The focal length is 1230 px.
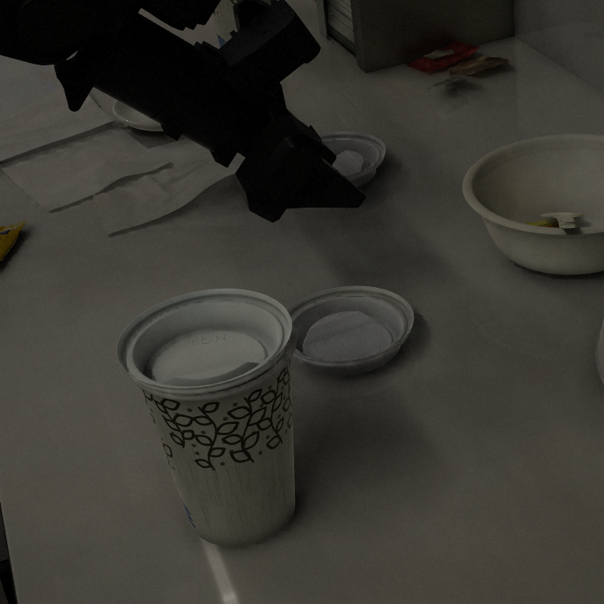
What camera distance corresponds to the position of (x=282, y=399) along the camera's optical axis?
2.085 ft

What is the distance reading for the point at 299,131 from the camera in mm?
785

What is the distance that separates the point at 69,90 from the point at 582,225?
0.387 m

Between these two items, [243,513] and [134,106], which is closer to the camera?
[243,513]

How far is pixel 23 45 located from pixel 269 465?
1.036ft

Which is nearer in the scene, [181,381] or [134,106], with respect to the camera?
[181,381]

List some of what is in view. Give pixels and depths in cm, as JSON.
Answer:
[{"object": "brown packet", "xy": [471, 68], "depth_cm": 119.8}, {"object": "patterned paper cup", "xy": [217, 441], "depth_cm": 62.4}, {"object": "white plastic lid", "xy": [329, 333], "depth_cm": 83.4}, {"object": "red packet", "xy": [457, 52], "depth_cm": 122.8}, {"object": "napkin", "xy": [93, 171], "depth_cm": 110.7}]

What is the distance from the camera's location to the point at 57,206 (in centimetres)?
105.9

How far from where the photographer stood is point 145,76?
80.0 cm

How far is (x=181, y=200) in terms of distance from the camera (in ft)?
3.365

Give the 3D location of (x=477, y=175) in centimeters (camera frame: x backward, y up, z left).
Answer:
(-90.4, 9.3, -12.9)

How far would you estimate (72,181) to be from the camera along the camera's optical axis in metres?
1.095

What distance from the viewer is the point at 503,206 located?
0.929 meters

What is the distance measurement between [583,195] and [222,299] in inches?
14.97

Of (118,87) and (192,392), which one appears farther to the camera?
(118,87)

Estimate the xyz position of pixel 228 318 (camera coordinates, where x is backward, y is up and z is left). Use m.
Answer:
(-0.671, -0.009, 0.040)

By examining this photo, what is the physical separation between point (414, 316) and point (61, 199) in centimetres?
39.5

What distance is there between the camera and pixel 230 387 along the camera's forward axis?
602mm
